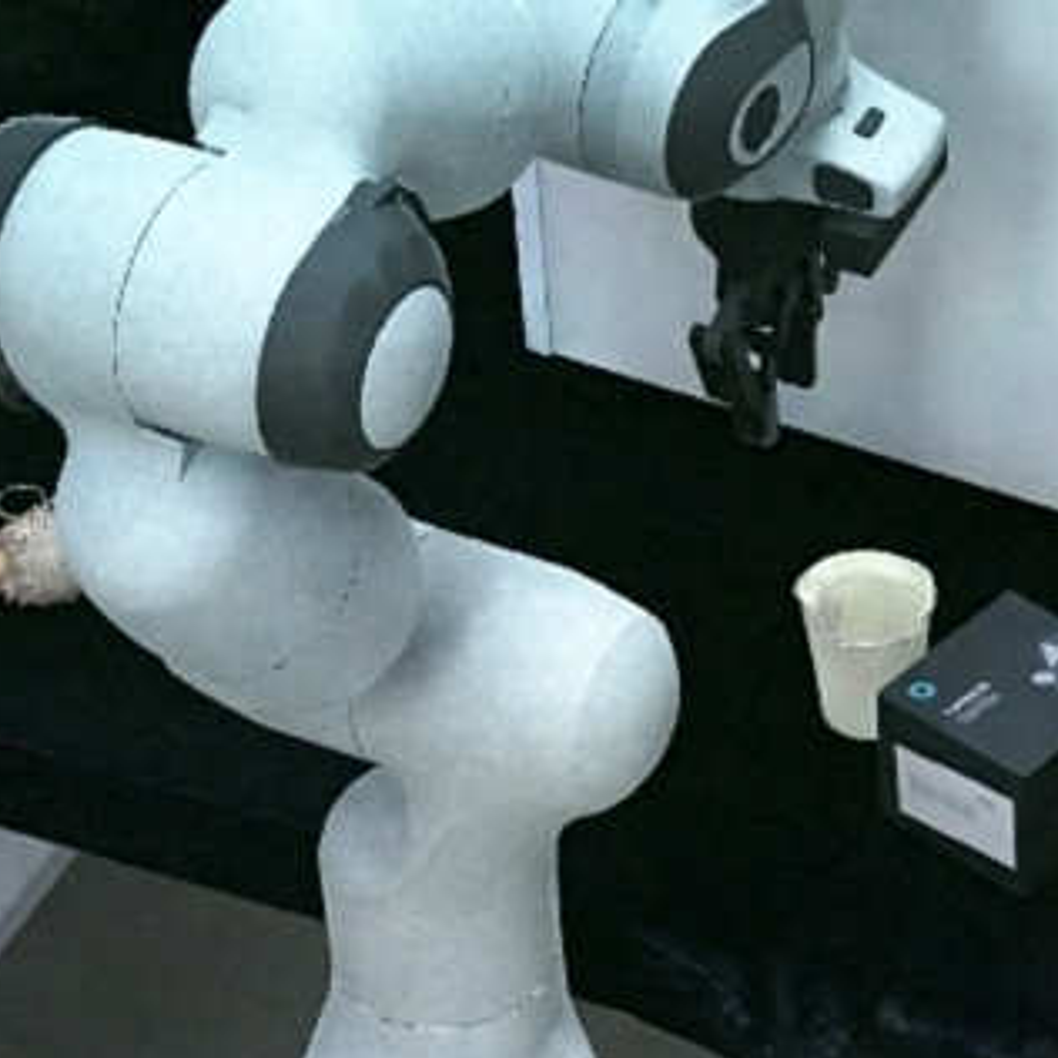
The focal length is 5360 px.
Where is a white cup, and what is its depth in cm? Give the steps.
Pixel: (848, 641)
Opposite edges: (863, 553), (863, 739)
Size in the image = 739 − 553 = 186 px
Real size ≈ 10.0 cm
Distance = focal length × real size / size in the image = 5360 × 10.0 / 186 = 288.2 cm
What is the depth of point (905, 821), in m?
2.81
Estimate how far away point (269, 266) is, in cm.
208.1
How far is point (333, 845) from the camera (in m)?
2.50
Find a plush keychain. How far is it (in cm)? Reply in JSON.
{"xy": [35, 547], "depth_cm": 295.1}
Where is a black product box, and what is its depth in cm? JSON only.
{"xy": [1049, 738], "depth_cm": 273.5}
